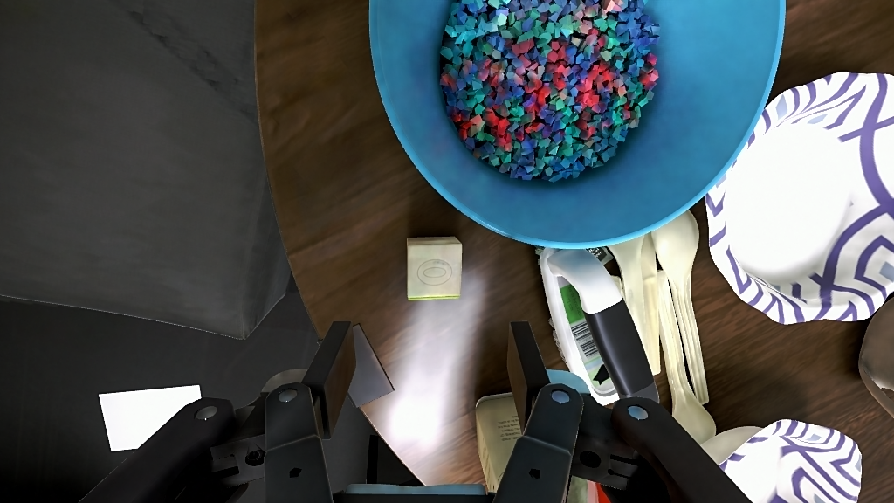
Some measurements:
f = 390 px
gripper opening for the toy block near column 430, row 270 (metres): 0.029
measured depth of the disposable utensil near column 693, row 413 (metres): 0.267
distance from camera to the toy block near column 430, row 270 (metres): 0.207
